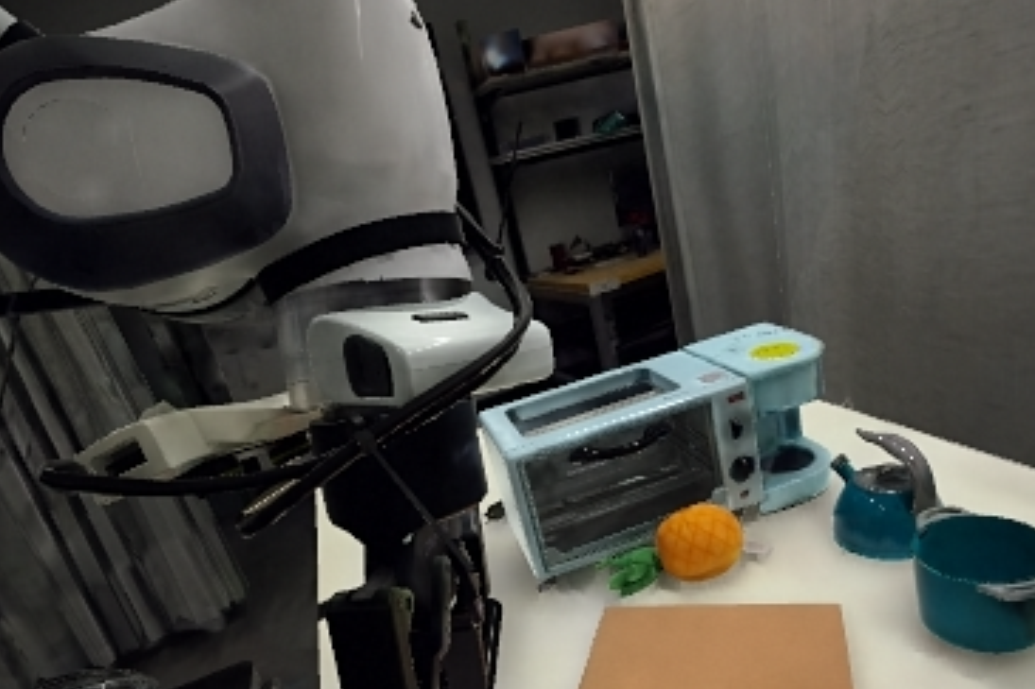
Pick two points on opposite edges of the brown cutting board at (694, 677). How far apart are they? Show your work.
Real span ≈ 25.0 cm
Edges: (581, 677), (850, 677)
Apparent span = 850 − 581 = 269 px
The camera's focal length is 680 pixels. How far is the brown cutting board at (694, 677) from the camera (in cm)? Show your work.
Distance = focal length × real span / apparent span = 680 × 25.0 / 269 = 63.2 cm
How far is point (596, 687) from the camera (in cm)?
66.4
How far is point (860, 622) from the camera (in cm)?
68.3
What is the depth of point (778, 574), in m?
0.79
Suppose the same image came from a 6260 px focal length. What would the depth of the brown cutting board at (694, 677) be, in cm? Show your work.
Distance = focal length × real span / apparent span = 6260 × 25.0 / 269 = 581.8 cm
